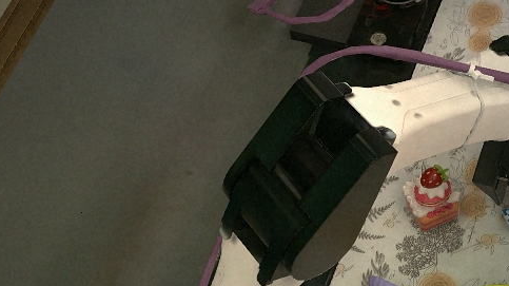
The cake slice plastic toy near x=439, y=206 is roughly 0.055 meters across.
